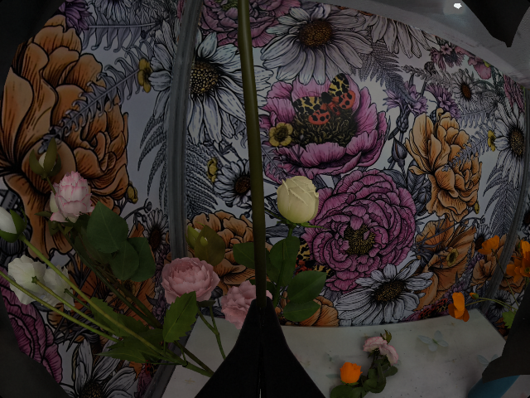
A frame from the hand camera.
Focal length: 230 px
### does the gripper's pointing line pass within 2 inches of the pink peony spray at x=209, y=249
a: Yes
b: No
b

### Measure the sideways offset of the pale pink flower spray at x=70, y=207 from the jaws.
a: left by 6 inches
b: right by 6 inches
a

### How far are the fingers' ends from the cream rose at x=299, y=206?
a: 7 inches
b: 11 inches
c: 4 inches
a

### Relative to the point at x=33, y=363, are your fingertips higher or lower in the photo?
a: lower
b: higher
b

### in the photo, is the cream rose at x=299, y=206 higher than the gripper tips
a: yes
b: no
a

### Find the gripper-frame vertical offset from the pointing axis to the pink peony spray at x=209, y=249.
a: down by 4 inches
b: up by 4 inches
a

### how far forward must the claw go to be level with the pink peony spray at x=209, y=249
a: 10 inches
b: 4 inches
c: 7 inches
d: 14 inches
c

